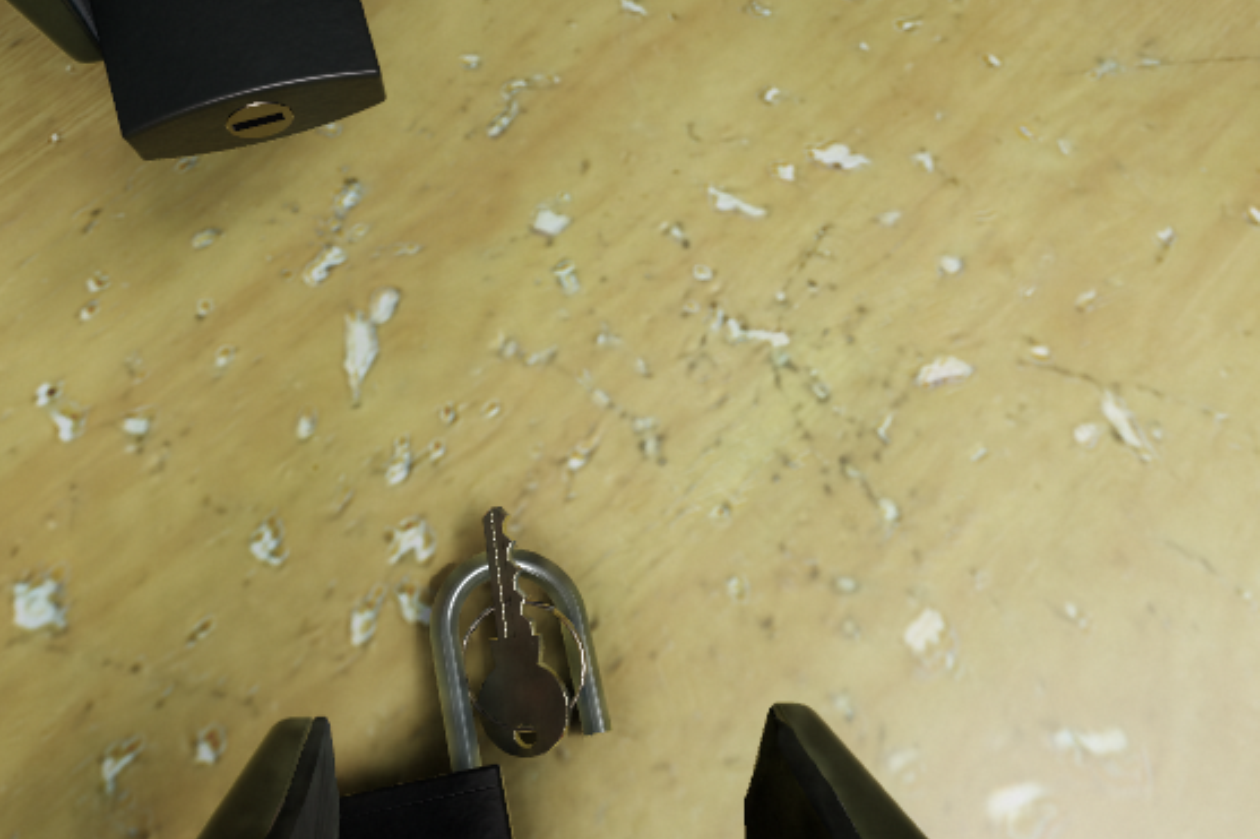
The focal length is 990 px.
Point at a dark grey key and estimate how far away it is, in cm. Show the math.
Location: (516, 702)
Edge pixels: (497, 506), (542, 754)
Size in the image = √((542 − 497)² + (754 − 506)²) = 252 px
Actual size ≈ 4.1 cm
Depth = focal length × actual size / size in the image = 990 × 4.1 / 252 = 16.1 cm
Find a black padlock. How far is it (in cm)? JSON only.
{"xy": [254, 21], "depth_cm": 12.0}
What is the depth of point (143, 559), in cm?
17.7
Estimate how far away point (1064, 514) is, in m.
0.177
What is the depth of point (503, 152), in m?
0.206
